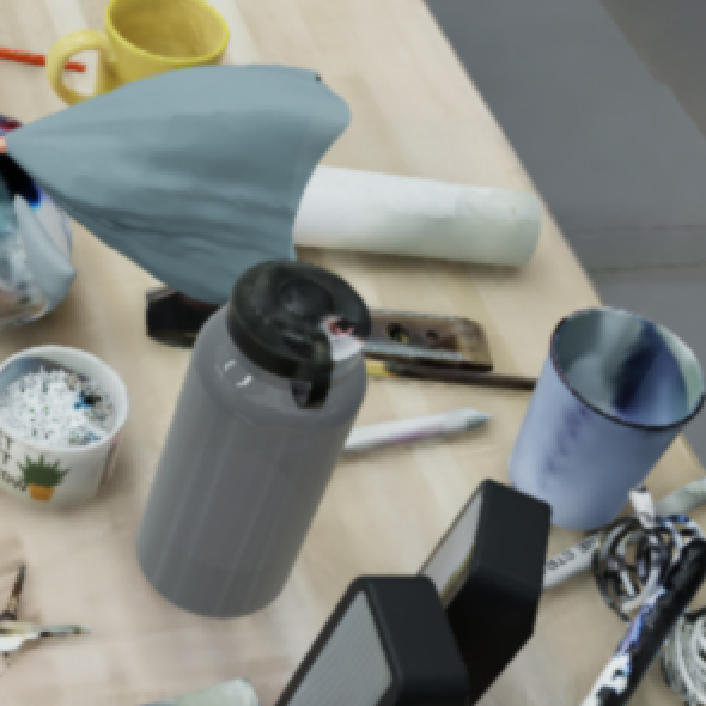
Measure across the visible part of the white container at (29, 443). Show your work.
Real size ≈ 9.3 cm
Edge pixels: (47, 504), (64, 347)
Apparent size = √((64 − 47)² + (504 − 347)²) = 158 px
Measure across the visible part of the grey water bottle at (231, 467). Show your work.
Real size ≈ 8.9 cm
Edge pixels: (165, 444), (322, 500)
Apparent size = √((322 − 165)² + (500 − 444)²) = 167 px
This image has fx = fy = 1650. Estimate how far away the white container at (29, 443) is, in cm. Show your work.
Depth = focal length × real size / apparent size = 1650 × 9.3 / 158 = 97.1 cm
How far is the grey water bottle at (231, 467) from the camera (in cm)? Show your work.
Depth = focal length × real size / apparent size = 1650 × 8.9 / 167 = 87.9 cm
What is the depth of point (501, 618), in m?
0.797
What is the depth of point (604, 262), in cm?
281.7
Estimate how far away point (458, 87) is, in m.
1.349
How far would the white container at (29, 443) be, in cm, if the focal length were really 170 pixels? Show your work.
Depth = focal length × real size / apparent size = 170 × 9.3 / 158 = 10.0 cm
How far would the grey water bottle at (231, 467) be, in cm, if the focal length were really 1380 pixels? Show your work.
Depth = focal length × real size / apparent size = 1380 × 8.9 / 167 = 73.5 cm
